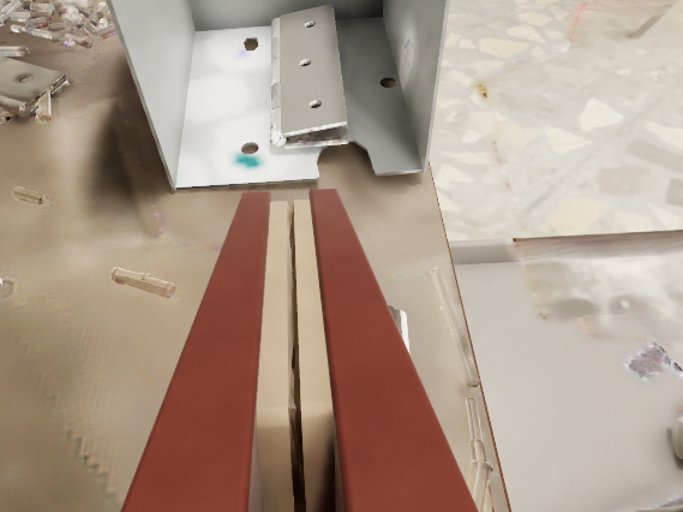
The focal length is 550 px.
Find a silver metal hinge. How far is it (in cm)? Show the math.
Location: (311, 43)
Endpoints: (271, 80), (341, 73)
Size in the image = √((341 − 271)² + (80 − 73)²) = 70 px
Physical size ≈ 2.0 cm
Distance = focal length × physical size / size in the image = 550 × 2.0 / 70 = 15.7 cm
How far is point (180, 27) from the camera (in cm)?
16.0
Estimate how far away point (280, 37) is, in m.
0.165
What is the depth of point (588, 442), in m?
0.266
